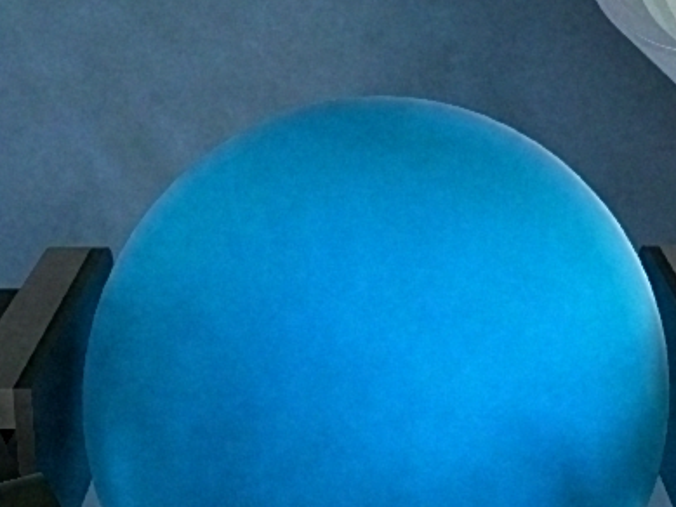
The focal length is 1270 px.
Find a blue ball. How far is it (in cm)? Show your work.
Pixel: (301, 283)
Edge pixels: (85, 359), (667, 359)
Apparent size = 667 - 85 = 582 px
True size ≈ 5.7 cm
Depth = focal length × true size / apparent size = 1270 × 5.7 / 582 = 12.4 cm
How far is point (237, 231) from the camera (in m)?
0.119
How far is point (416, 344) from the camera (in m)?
0.111
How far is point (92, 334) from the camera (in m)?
0.130
